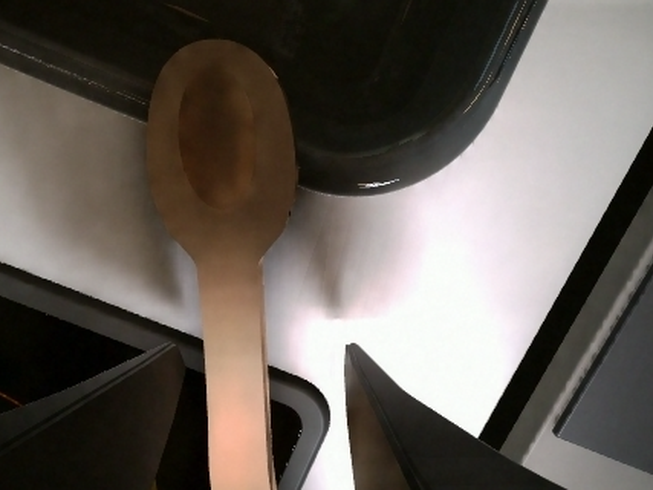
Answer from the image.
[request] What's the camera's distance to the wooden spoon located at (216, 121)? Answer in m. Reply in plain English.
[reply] The wooden spoon located at (216, 121) is at a depth of 0.106 meters.
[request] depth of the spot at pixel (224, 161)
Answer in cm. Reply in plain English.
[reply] The camera is separated from the spot at pixel (224, 161) by 10.8 centimeters.
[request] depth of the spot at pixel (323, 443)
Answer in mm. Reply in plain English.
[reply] In camera coordinates, the spot at pixel (323, 443) has a depth of 136 millimeters.
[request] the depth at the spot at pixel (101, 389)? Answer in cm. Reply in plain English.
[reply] Along the camera's viewing axis, the spot at pixel (101, 389) is 7.3 centimeters out.
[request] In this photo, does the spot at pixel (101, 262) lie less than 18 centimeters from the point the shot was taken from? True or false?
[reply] true
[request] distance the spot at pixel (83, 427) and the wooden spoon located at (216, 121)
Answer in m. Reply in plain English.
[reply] Measured point to point, the spot at pixel (83, 427) and the wooden spoon located at (216, 121) are 0.071 meters apart.
